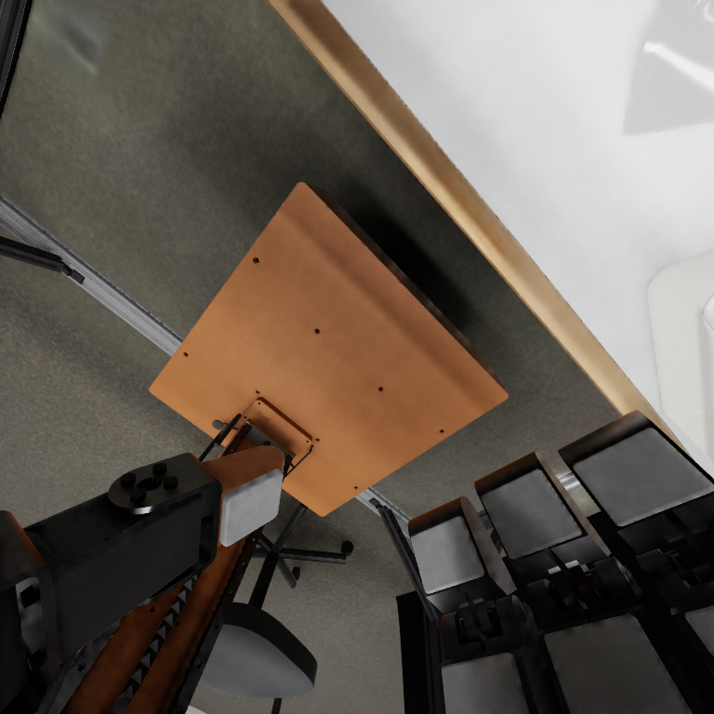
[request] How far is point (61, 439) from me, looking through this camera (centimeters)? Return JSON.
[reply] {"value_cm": 132.4}
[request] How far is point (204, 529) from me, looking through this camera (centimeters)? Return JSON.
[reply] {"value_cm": 10.8}
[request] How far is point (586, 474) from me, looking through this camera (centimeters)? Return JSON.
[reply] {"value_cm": 10.0}
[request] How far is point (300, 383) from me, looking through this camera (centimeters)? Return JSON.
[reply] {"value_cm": 67.9}
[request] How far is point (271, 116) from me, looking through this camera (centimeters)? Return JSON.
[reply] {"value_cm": 72.7}
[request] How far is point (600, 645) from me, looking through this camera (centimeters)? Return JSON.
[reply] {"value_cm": 8.3}
